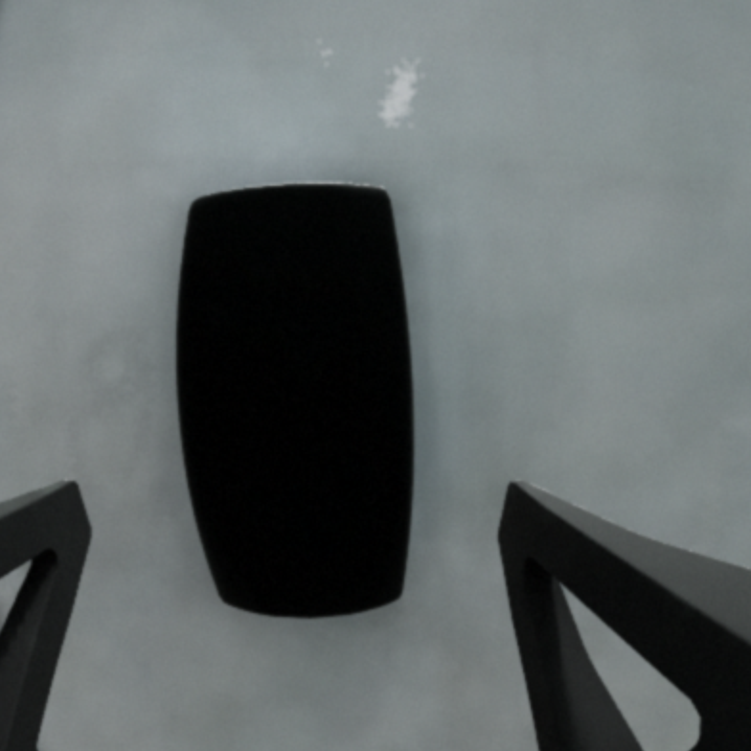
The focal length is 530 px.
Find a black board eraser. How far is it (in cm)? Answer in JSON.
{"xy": [255, 453], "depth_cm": 10.7}
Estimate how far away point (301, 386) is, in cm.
10.6
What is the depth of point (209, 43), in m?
0.152
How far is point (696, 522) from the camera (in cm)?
15.4
